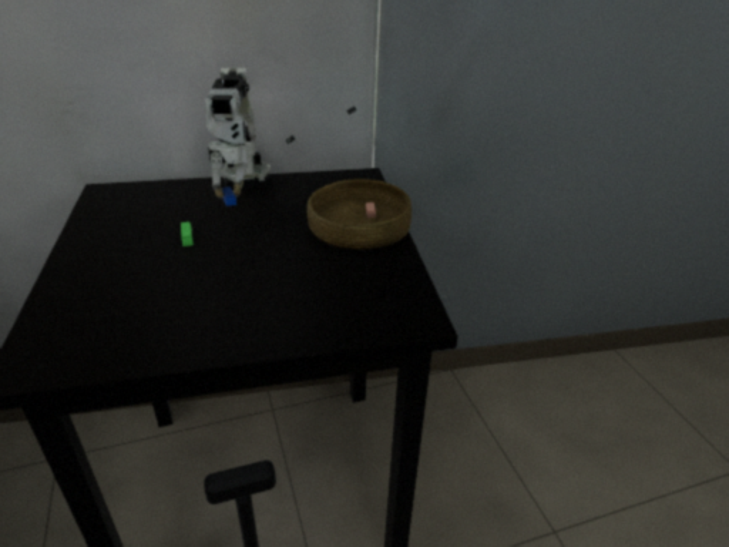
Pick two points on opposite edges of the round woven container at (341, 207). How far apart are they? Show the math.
Actual size ≈ 20.1 cm
Edges: (307, 214), (411, 214)
Apparent size = 411 − 307 = 104 px
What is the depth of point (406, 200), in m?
1.121
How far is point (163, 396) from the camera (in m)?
0.837
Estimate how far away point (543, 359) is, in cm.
190.5
